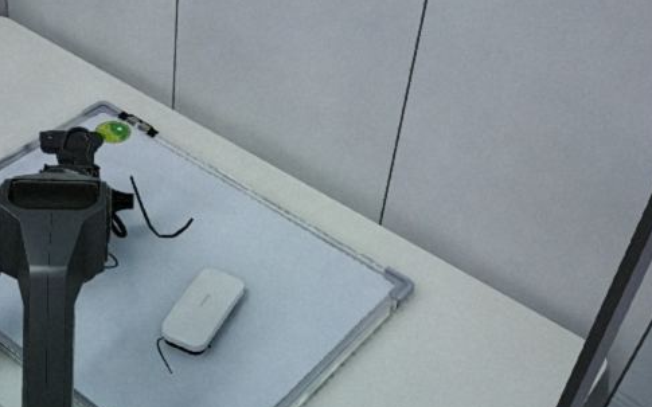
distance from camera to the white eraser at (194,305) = 4 feet.
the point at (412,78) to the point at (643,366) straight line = 4 feet.
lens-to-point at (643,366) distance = 8 feet.
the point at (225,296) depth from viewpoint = 4 feet.
